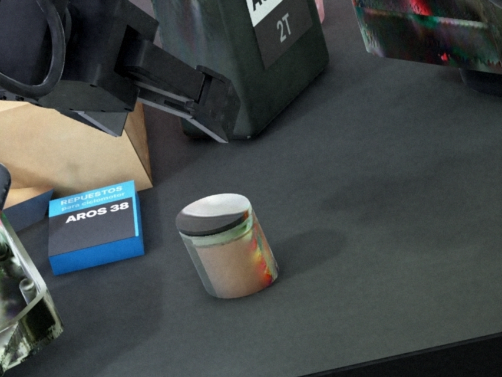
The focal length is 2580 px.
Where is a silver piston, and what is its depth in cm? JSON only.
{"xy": [231, 239], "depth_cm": 158.0}
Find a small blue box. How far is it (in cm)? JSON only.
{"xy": [78, 222], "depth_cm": 172.8}
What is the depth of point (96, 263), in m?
1.70
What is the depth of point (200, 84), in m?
1.48
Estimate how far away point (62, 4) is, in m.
1.44
